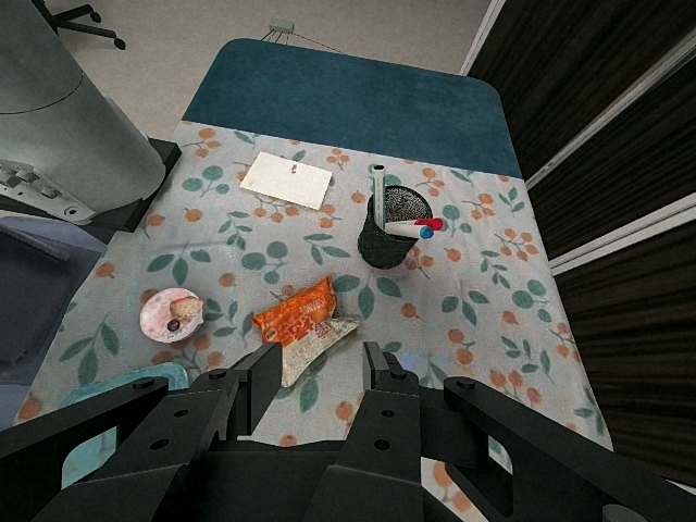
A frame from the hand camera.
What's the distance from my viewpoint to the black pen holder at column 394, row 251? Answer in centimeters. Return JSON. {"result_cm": 34}
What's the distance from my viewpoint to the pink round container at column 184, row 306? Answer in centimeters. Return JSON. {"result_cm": 30}
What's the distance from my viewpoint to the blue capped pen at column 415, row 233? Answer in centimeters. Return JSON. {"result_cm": 30}
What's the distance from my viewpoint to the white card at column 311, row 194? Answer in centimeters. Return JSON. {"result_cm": 44}
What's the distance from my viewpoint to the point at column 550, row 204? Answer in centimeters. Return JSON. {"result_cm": 92}
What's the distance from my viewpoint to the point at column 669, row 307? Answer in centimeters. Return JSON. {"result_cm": 49}
